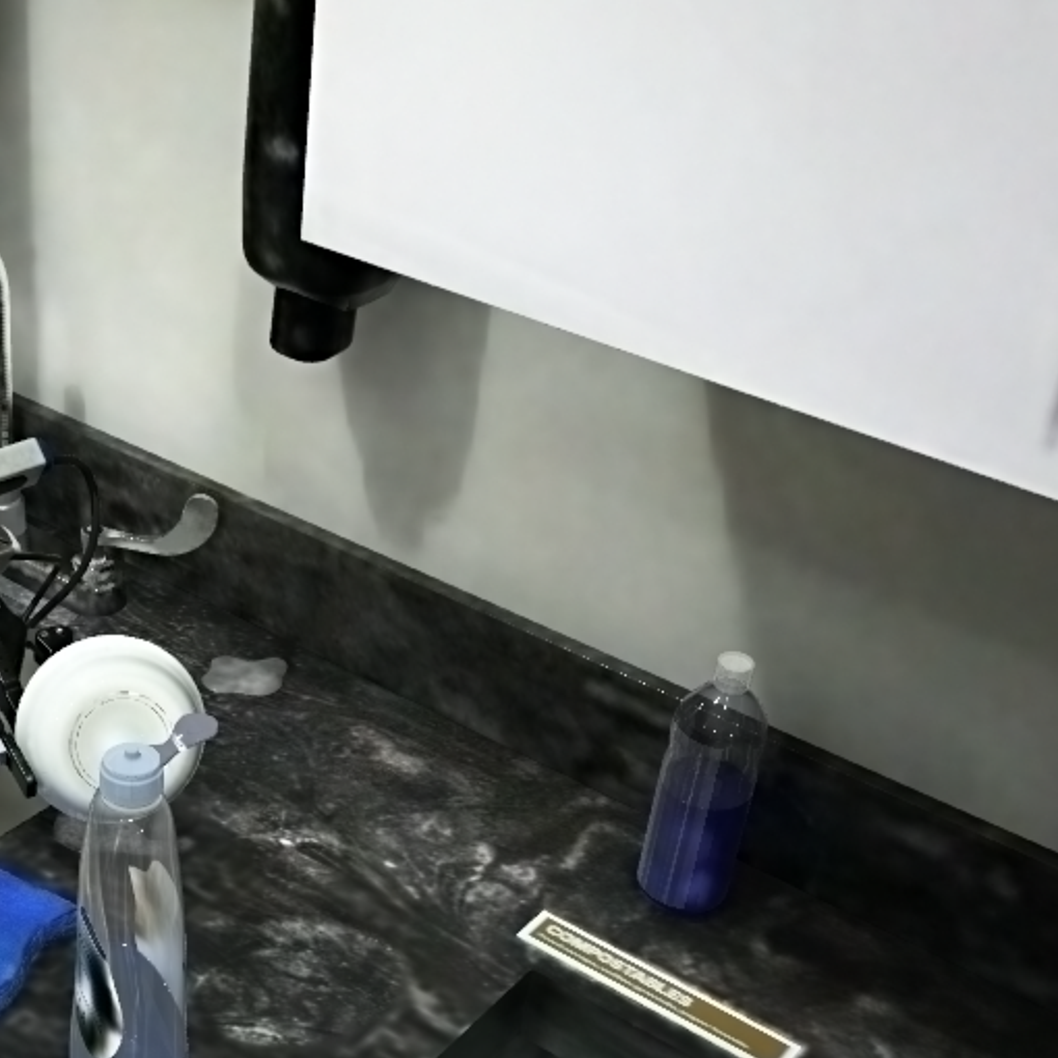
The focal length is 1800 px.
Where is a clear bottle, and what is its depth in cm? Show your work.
Location: (683, 797)
Edges: (655, 787), (748, 809)
Size in pixels = sqrt((748 - 655)**2 + (809 - 787)**2) = 96 px
Actual size ~ 5.8 cm
Distance = focal length * actual size / size in pixels = 1800 * 5.8 / 96 = 108.8 cm
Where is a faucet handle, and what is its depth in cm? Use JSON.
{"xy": [181, 538], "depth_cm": 138.0}
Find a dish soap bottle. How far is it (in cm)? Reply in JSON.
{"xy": [119, 957], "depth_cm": 89.6}
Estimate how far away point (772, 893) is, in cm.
118.8
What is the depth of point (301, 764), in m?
1.271
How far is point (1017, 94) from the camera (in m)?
0.604
